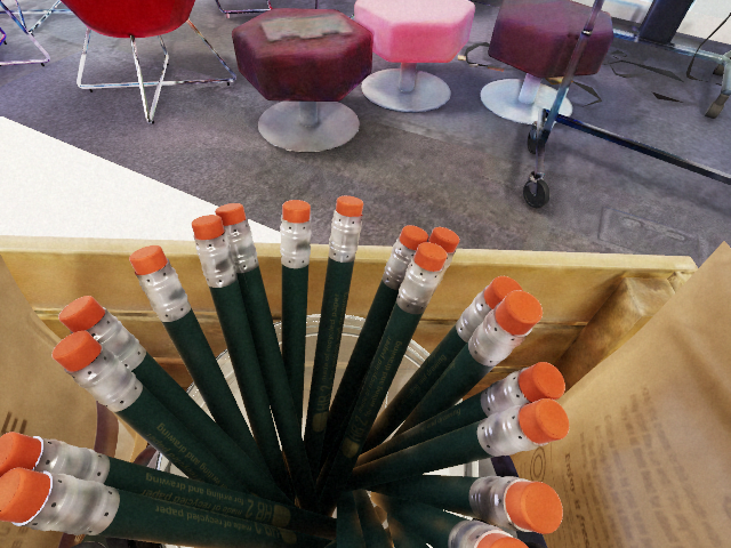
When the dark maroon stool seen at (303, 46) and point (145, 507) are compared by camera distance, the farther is the dark maroon stool seen at (303, 46).
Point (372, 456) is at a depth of 14 cm.
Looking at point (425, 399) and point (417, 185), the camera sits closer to point (425, 399).
